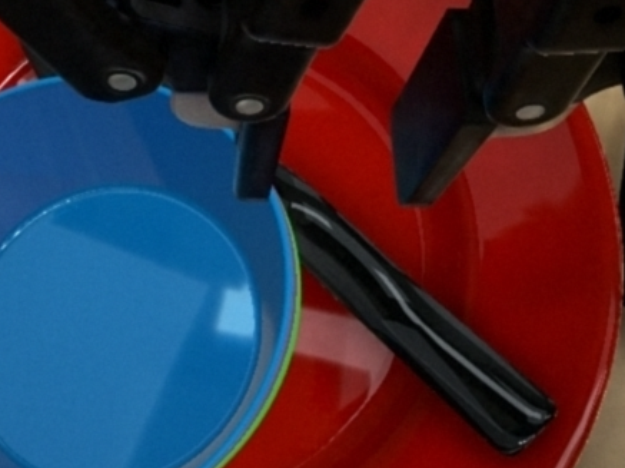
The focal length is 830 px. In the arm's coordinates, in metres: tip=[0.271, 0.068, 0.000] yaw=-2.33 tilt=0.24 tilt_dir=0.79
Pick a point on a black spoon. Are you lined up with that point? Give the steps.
Black spoon: pixel (319, 232)
Going straight down, the gripper lands at: (341, 274)
Gap right in the picture ≈ -0.005 m
Gap up in the picture ≈ 0.011 m
Picture right, in the arm's axes = (cos(yaw), sin(yaw)) = (cos(-2.33), sin(-2.33)) = (-0.688, -0.725)
Picture up, in the arm's axes = (-sin(yaw), cos(yaw)) = (0.725, -0.688)
Move = gap right × picture right + gap up × picture up = -0.005 × (-0.688, -0.725) + 0.011 × (0.725, -0.688) = (0.011, -0.004) m
Goal = tip + move = (0.271, 0.068) + (0.011, -0.004) = (0.282, 0.064) m
Length of the move = √(0.011² + (-0.004)²) = 0.012 m
Lined up (within 0.02 m)? 0.012 < 0.02, so yes
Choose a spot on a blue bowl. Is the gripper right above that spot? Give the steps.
Blue bowl: pixel (19, 349)
Going straight down, the gripper lands at: (341, 274)
Gap right in the picture ≈ -0.098 m
Gap up in the picture ≈ -0.016 m
Picture right, in the arm's axes = (cos(yaw), sin(yaw)) = (cos(-2.33), sin(-2.33)) = (-0.688, -0.725)
Picture up, in the arm's axes = (-sin(yaw), cos(yaw)) = (0.725, -0.688)
Move = gap right × picture right + gap up × picture up = -0.098 × (-0.688, -0.725) + (-0.016) × (0.725, -0.688) = (0.056, 0.082) m
Goal = tip + move = (0.271, 0.068) + (0.056, 0.082) = (0.327, 0.150) m
Length of the move = √(0.056² + 0.082²) = 0.099 m
Lined up (within 0.02 m)? 0.099 ≥ 0.02, so no
